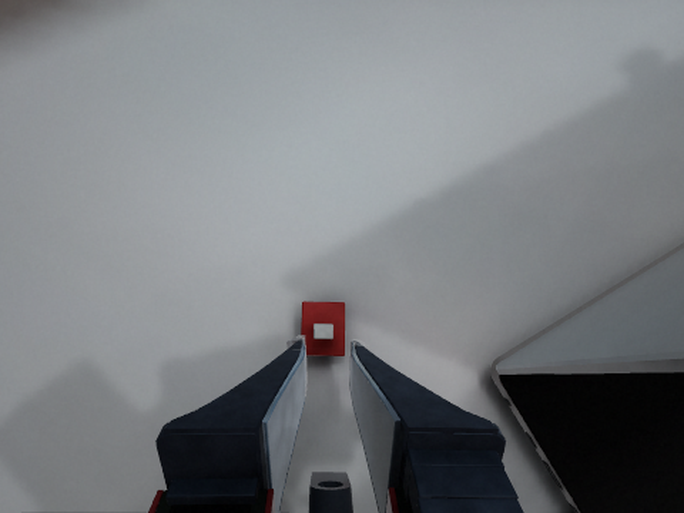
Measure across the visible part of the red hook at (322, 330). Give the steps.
True span ≈ 2.9 cm
Edge pixels: (322, 302), (322, 355)
Apparent span = 355 - 302 = 53 px
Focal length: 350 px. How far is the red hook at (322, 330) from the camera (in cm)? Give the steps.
Distance = focal length · true span / apparent span = 350 · 2.9 / 53 = 19.2 cm
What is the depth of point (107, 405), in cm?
19.8
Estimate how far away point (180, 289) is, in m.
0.21
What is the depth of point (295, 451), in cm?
19.5
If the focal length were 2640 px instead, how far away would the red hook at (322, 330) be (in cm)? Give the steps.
Distance = focal length · true span / apparent span = 2640 · 2.9 / 53 = 144.5 cm
